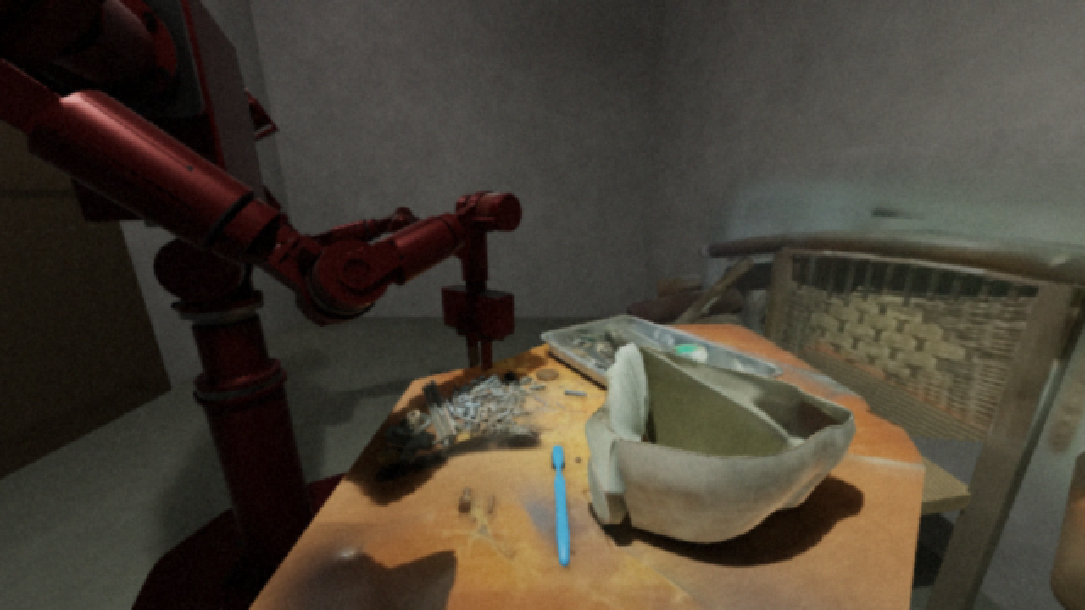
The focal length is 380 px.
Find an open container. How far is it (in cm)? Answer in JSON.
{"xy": [695, 470], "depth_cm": 34.9}
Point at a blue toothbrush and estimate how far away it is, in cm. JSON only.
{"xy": [556, 466], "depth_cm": 50.5}
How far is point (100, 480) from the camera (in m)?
1.49
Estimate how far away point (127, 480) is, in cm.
148.9
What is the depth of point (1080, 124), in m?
0.84
